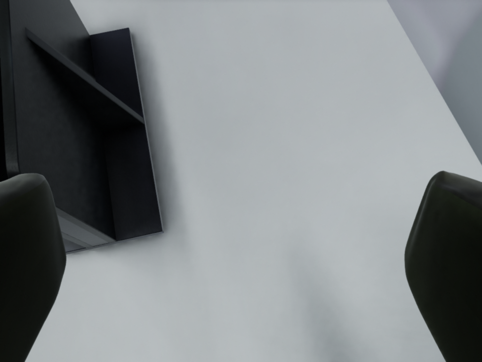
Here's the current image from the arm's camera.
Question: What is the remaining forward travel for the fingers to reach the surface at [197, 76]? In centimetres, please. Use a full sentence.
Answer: Along the gripper's pointing direction, the surface at [197, 76] lies ahead of the fingertips by 24.2 centimetres.

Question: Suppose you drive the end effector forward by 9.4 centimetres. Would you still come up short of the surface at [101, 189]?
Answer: Yes.

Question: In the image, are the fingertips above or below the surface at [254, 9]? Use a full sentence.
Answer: In the image, the fingertips are below the surface at [254, 9].

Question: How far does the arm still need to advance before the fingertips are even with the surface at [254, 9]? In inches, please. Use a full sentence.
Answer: The gripper's remaining advance to be level with the surface at [254, 9] is 11.0 inches.

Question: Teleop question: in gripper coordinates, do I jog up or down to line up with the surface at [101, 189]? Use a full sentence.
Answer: For pointing at the surface at [101, 189], the required vertical shift in the gripper's own frame is down.

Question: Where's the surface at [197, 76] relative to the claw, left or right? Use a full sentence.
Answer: The surface at [197, 76] lies to the gripper's left.

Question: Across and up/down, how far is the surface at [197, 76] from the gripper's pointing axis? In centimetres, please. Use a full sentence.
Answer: The in-plane displacement from the gripper axis to the surface at [197, 76] amounts to 3.2 centimetres left and 1.6 centimetres down.

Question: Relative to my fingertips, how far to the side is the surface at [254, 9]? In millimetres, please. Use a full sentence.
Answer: With respect to the gripper tips, the lateral displacement of the surface at [254, 9] is 11 millimetres right.

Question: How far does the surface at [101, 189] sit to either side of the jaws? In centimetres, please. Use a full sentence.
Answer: Measured sideways from the fingers, the position of the surface at [101, 189] is 8.5 centimetres left.

